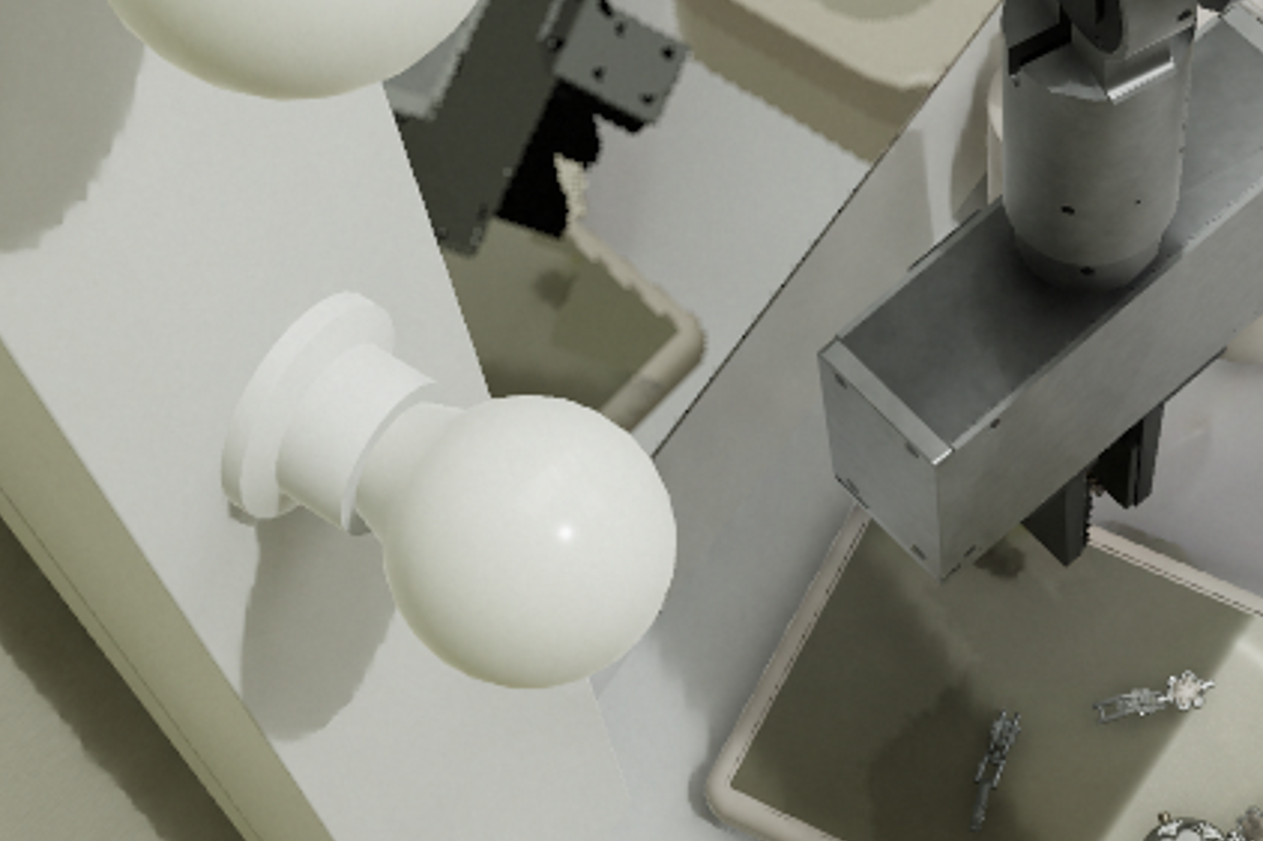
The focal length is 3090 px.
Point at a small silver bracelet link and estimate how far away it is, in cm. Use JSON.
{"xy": [1144, 698], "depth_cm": 92.9}
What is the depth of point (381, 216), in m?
0.594
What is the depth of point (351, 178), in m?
0.575
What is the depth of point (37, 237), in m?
0.493
